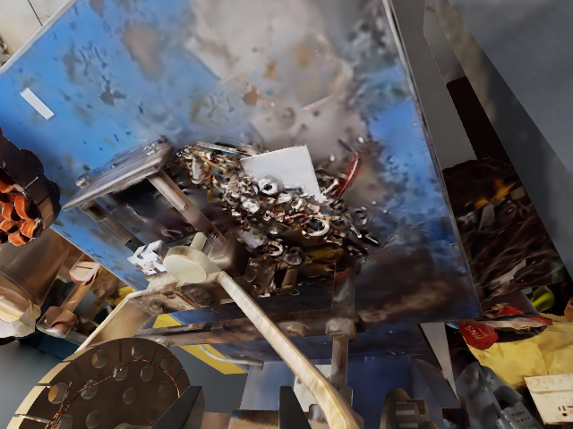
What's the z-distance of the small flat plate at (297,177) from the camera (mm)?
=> approx. 220mm
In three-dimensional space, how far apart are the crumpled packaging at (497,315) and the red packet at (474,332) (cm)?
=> approx. 7.4cm
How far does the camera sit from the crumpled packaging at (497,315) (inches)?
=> approx. 23.2in
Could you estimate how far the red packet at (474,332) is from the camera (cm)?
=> approx. 64.0cm
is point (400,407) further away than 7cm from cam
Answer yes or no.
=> yes
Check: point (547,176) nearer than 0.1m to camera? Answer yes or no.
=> no
